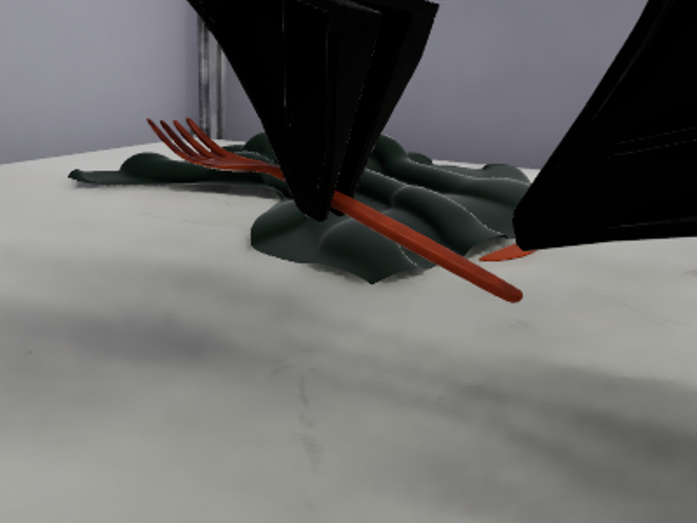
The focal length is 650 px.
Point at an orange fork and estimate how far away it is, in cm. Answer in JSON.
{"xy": [499, 290], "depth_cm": 21.0}
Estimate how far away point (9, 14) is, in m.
0.64
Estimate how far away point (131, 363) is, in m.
0.23
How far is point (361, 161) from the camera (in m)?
0.24
